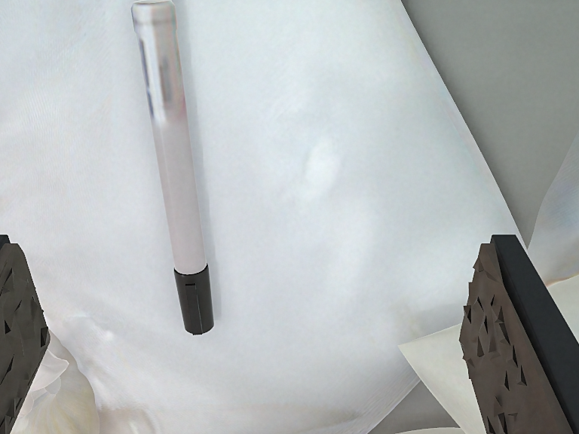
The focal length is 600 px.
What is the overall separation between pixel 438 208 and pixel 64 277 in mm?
177

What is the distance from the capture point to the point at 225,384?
1.053ft

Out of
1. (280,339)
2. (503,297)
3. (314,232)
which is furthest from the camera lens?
(280,339)

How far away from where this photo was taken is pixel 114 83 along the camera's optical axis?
0.800ft

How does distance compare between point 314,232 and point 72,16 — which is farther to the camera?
point 314,232

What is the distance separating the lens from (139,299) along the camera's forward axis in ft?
0.962

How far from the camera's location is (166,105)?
0.771ft

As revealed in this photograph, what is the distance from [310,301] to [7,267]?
20.7 cm

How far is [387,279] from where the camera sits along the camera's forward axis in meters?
0.293

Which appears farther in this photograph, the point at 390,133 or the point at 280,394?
the point at 280,394

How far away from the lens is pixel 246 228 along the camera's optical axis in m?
0.277

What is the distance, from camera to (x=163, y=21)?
221mm

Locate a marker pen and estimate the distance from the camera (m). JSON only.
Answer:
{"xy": [162, 13], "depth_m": 0.220}

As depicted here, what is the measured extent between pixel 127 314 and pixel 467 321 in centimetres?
22.0

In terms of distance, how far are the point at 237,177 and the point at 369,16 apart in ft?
0.284

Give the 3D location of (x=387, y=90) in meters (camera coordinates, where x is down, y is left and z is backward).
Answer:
(-0.052, -0.040, -0.249)

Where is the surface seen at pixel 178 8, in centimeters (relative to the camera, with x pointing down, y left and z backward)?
(-8.0, 4.2, -23.1)

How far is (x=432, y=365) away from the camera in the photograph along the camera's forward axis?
274 mm

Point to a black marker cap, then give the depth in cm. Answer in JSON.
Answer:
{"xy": [191, 307], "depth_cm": 27.8}
